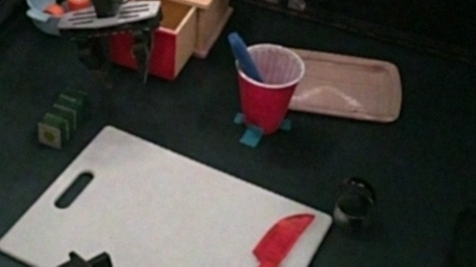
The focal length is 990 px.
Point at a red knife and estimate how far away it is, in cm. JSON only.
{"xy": [294, 228], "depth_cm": 131.1}
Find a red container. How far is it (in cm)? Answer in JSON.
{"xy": [279, 80], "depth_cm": 148.4}
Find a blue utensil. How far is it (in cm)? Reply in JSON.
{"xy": [249, 72], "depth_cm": 142.8}
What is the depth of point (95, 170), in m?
1.393
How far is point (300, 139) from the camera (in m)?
1.469
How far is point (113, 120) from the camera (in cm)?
149.3
